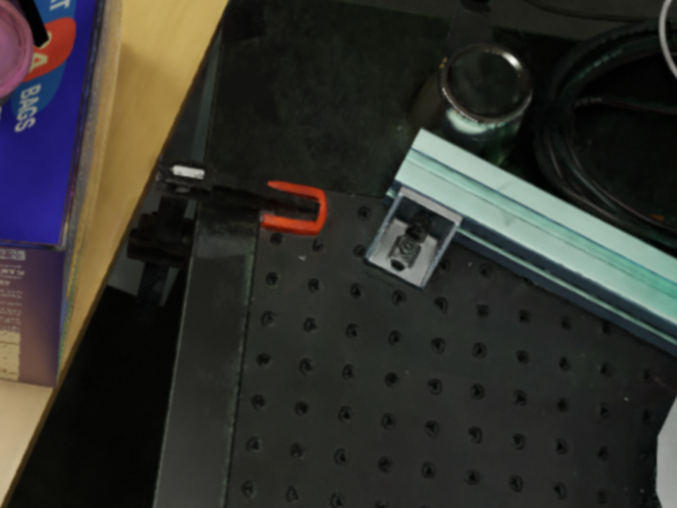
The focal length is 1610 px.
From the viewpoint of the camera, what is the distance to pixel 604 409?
0.969 metres

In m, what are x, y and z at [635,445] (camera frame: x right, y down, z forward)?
(0.173, 0.111, 0.962)

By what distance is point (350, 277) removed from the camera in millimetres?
967

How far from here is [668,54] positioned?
1.055 metres

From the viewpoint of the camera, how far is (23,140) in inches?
29.83

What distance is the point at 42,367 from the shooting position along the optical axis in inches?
34.87

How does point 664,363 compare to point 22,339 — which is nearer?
point 22,339

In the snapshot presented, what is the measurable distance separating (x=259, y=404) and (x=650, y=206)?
0.284 meters

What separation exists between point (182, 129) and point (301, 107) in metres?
0.325

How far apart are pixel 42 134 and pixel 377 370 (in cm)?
28.5

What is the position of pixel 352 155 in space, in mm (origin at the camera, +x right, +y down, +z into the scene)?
(9, -62, 1009)

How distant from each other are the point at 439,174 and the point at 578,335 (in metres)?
0.127

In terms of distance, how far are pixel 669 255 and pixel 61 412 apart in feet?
2.888

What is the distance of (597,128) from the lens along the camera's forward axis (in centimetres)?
104.5

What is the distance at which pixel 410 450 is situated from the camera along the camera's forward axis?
93.6 cm

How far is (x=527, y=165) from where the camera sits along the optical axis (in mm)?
1027

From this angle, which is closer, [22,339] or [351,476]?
[22,339]

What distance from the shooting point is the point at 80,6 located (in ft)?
2.514

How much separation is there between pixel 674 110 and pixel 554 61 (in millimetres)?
82

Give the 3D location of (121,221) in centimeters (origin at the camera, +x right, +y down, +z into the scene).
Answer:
(-13.1, -2.0, 96.6)
